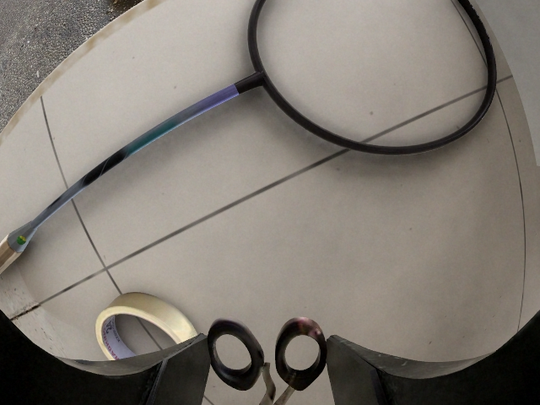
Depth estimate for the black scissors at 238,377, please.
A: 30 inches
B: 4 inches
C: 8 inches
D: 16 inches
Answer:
B
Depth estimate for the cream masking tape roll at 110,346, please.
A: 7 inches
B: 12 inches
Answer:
A
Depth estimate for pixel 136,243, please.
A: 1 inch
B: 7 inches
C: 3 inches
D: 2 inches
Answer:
B
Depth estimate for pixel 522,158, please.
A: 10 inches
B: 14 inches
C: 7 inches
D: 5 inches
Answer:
C
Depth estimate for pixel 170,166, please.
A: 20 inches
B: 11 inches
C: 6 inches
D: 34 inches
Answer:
C
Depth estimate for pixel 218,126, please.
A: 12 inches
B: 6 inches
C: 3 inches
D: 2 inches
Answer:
B
